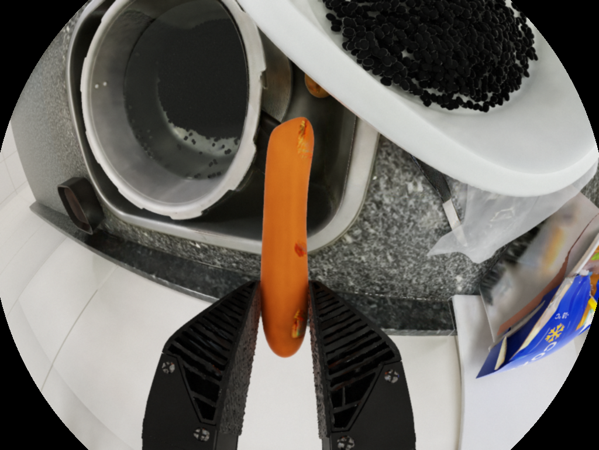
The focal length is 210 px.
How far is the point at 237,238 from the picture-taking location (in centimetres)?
25.8

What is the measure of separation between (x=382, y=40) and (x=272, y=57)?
0.456 feet

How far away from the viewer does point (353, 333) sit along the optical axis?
0.067 m

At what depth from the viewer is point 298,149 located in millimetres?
114

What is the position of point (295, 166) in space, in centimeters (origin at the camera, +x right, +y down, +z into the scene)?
(-0.2, -3.1, 11.1)

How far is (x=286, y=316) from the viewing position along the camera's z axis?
3.18 inches

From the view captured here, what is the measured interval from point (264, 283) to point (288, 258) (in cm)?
1.6

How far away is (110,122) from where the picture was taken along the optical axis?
224mm

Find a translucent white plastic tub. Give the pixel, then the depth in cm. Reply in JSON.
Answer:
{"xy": [517, 275], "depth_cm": 15.2}

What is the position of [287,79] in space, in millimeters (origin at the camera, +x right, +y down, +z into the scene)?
(-16, -200, 244)

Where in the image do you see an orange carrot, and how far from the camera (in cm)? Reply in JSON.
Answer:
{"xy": [290, 228], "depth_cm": 9.9}

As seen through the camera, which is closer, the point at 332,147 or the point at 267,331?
the point at 267,331

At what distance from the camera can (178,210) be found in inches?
9.73

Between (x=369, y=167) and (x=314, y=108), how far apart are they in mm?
185

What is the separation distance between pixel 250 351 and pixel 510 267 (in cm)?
29.8

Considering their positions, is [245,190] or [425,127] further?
[245,190]

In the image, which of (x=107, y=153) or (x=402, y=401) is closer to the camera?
(x=402, y=401)

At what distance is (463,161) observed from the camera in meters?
0.063

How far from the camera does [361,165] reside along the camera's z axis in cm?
17.1
